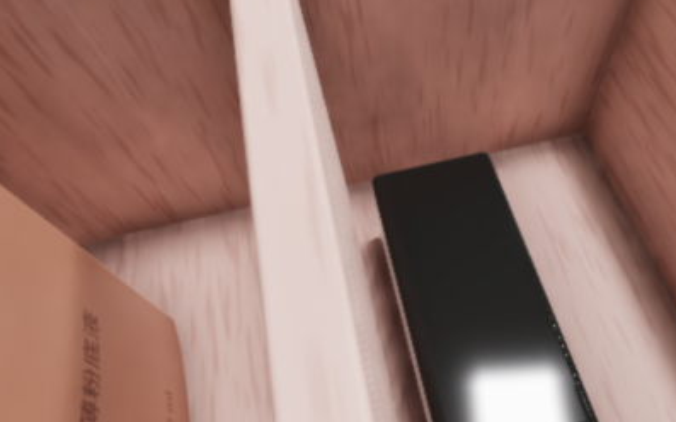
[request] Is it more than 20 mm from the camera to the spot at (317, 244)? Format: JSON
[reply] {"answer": true}
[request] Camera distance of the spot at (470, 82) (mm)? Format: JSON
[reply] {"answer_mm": 85}
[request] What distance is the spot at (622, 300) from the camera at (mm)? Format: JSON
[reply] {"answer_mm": 83}
